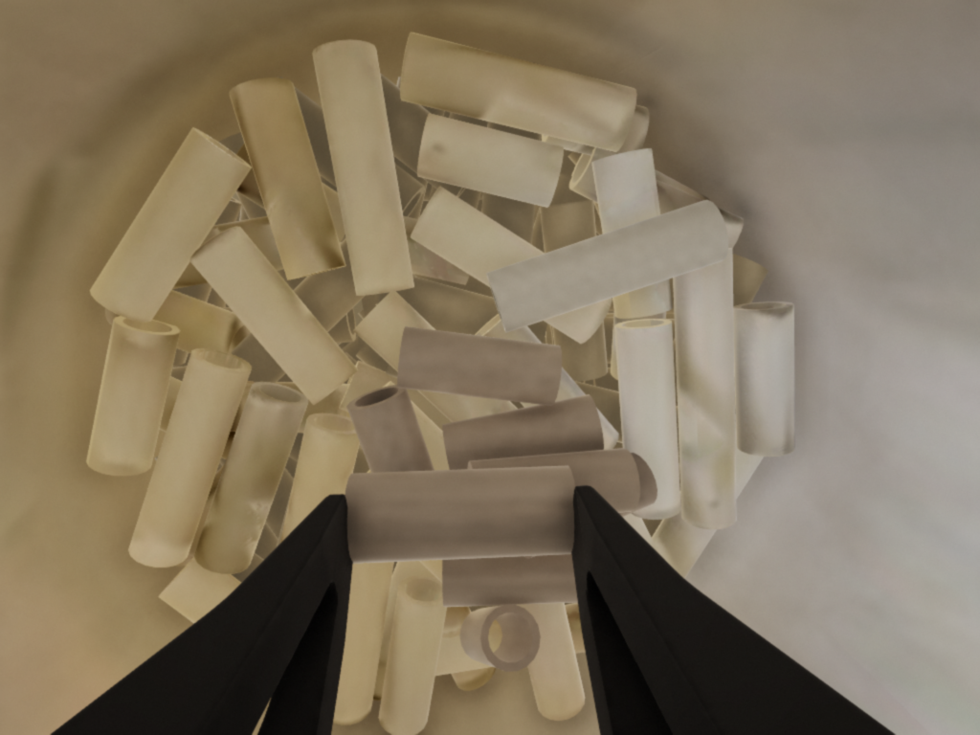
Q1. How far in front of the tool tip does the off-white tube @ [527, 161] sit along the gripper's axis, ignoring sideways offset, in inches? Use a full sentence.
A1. Along the gripper's pointing direction, the off-white tube @ [527, 161] lies ahead of the fingertips by 3.4 in.

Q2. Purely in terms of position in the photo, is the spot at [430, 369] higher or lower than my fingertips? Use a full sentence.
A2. In the photo, the spot at [430, 369] appears higher than the fingertips.

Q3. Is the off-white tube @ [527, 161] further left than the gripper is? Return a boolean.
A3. False

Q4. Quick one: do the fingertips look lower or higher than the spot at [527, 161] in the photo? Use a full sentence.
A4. The fingertips are lower in the photo.

